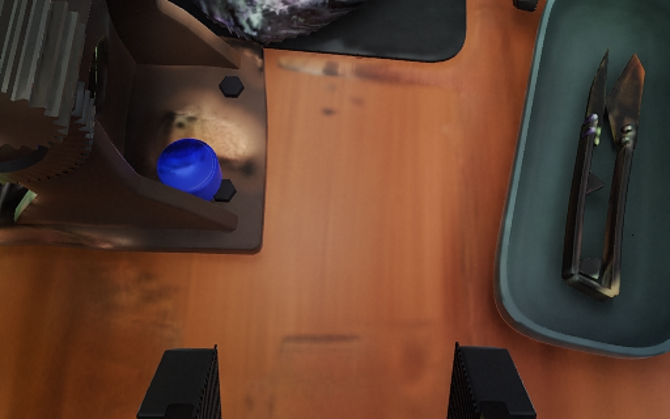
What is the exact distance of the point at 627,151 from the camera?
25.4 cm

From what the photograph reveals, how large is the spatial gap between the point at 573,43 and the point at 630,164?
0.063 meters

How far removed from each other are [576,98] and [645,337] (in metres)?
0.101

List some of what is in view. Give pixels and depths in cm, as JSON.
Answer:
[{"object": "thread snips", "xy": [631, 80], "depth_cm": 26.8}]

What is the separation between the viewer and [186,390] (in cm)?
10.0

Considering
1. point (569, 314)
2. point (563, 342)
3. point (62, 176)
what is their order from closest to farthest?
point (62, 176) → point (563, 342) → point (569, 314)

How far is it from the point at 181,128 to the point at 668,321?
0.192 meters

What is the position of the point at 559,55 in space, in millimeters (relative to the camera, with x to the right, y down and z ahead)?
(97, -66, 280)

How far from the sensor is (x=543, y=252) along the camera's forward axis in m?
0.247

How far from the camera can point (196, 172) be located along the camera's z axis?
0.231 meters

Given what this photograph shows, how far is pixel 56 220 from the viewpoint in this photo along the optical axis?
233mm

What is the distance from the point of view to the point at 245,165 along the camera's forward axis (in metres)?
0.249

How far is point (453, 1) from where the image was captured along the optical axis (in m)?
0.289

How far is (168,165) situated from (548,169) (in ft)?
0.484

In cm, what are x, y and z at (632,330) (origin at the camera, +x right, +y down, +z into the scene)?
(10.8, 4.4, 23.5)

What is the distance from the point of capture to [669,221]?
0.245 meters

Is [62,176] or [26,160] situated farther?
[62,176]

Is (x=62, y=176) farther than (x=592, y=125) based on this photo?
No
